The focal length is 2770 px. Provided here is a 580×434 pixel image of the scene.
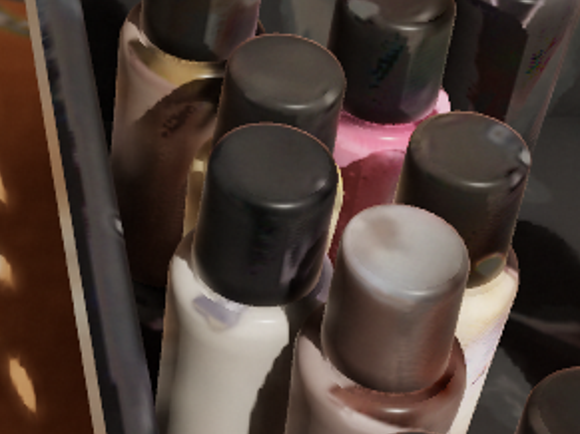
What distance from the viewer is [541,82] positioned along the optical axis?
1.938 ft

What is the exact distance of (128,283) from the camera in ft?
1.419

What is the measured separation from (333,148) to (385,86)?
19 millimetres

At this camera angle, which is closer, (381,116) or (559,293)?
(381,116)

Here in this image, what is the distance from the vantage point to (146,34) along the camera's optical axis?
21.21 inches

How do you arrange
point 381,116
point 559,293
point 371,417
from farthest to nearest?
1. point 559,293
2. point 381,116
3. point 371,417

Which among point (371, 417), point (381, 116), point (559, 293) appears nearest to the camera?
point (371, 417)

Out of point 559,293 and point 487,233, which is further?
point 559,293

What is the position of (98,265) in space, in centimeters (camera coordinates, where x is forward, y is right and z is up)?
(43.3, -3.0, -0.8)

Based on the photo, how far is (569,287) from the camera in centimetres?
59.8

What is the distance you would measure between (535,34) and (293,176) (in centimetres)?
12.0

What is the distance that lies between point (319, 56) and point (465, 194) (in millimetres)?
40

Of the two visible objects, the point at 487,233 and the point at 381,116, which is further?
the point at 381,116

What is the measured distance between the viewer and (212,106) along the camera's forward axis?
1.773 feet

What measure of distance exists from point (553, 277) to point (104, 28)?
111mm

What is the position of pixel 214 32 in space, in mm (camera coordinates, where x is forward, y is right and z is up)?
(531, -15, 35)

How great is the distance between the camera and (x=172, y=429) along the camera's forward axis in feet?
1.668

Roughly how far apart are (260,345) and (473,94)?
12.5 cm

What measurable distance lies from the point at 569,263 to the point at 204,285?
14.0 cm

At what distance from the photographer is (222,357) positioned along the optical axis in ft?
1.601

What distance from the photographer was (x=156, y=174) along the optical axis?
0.554 m

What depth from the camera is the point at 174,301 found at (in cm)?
49.0

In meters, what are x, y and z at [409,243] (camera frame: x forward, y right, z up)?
(0.463, 0.020, -0.004)
